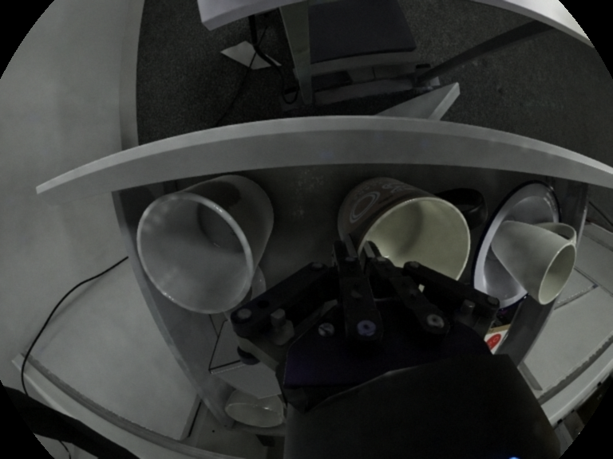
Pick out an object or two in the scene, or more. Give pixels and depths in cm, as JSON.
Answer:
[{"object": "white mug", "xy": [547, 268], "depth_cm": 13.0}]

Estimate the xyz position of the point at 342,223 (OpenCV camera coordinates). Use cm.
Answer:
(3.1, -0.5, 19.7)

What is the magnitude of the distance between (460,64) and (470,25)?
25.81 inches

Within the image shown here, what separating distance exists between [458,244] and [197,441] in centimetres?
42.6

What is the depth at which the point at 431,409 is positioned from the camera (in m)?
0.03

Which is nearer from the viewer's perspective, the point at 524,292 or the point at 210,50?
the point at 524,292

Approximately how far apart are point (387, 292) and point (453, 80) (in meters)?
1.09

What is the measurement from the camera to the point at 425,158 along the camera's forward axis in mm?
91

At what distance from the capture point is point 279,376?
6.5 centimetres

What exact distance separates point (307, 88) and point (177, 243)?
498 mm

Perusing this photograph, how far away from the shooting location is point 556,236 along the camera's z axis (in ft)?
0.45

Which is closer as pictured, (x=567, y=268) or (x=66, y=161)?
(x=567, y=268)

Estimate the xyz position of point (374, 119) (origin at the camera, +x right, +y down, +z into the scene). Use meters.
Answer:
(0.025, -0.041, 0.078)

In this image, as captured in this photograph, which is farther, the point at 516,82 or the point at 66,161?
the point at 516,82

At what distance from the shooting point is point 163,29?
0.66 m

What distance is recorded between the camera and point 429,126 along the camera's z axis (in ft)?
0.26

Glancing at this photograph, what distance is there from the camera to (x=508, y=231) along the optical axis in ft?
0.65

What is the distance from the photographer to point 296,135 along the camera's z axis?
8.3 centimetres
